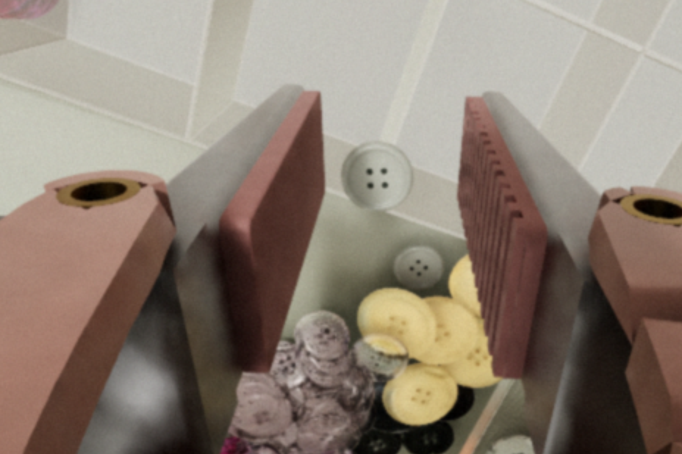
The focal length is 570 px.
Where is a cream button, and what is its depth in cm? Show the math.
Location: (375, 310)
Edge pixels: (361, 301), (436, 337)
Apparent size = √((436 - 361)² + (337 - 301)²) = 83 px
Physical size ≈ 2.9 cm
Depth = focal length × physical size / apparent size = 570 × 2.9 / 83 = 19.9 cm
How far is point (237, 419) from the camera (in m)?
0.220
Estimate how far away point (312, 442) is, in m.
0.231
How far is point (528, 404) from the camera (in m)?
0.062
